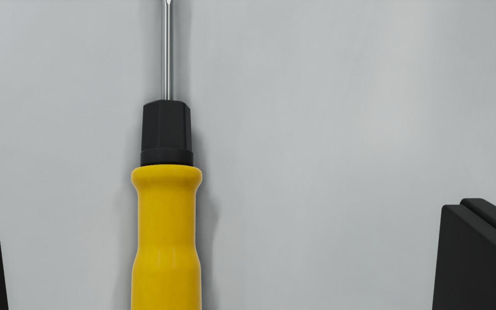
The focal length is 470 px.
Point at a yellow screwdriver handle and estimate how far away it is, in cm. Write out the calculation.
Location: (171, 215)
Edge pixels: (137, 237), (195, 237)
Span in pixels = 195 - 137 = 58 px
Actual span ≈ 1.5 cm
Depth = focal length * actual span / span in pixels = 470 * 1.5 / 58 = 12.2 cm
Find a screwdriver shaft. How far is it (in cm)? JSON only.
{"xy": [174, 141], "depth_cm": 12.6}
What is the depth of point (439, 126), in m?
0.155
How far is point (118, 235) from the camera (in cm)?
13.4
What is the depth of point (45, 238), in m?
0.132
